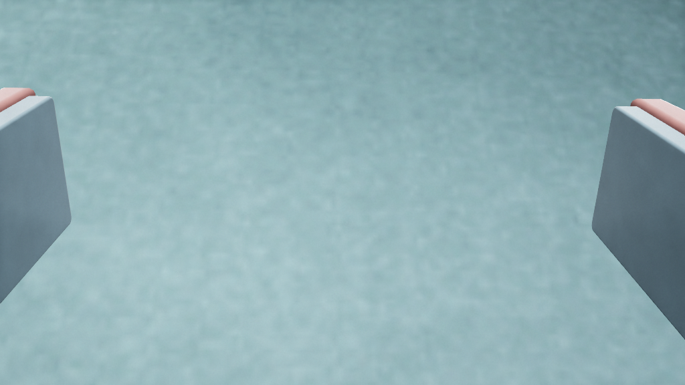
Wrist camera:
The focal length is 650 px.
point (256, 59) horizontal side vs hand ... Left
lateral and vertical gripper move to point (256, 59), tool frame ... Left 0.060 m, down 0.067 m
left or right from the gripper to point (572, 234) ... Right
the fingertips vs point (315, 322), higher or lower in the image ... Higher
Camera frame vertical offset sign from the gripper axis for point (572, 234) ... Down
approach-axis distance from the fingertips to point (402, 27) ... 0.441 m
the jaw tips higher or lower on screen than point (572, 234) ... Higher
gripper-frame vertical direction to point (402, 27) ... Down
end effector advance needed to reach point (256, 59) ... 0.411 m
